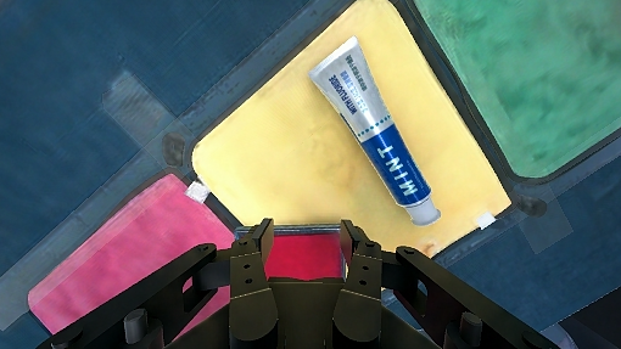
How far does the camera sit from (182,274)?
77mm

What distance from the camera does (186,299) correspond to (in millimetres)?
88

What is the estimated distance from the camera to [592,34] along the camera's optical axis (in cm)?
19.6

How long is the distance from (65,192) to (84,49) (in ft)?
0.541

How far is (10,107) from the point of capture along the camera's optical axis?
0.680ft

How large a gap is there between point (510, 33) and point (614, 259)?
324 mm

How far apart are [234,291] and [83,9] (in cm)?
31.7

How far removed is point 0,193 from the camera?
0.739 feet

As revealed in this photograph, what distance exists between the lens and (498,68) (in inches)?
7.85

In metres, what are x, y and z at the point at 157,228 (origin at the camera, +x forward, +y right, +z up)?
(0.230, -0.185, -0.065)

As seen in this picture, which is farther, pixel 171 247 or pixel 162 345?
pixel 171 247

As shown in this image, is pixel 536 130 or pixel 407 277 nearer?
pixel 407 277

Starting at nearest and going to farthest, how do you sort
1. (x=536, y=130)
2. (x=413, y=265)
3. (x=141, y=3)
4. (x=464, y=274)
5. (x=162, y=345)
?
(x=162, y=345) → (x=413, y=265) → (x=141, y=3) → (x=536, y=130) → (x=464, y=274)

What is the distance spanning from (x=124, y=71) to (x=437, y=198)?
377 mm

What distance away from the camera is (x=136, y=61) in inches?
7.86

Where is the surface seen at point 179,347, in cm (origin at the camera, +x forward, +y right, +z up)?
(5.0, -3.4, -4.5)

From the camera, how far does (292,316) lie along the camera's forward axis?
0.194 feet

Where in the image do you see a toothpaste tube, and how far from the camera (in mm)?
(363, 116), 177 mm
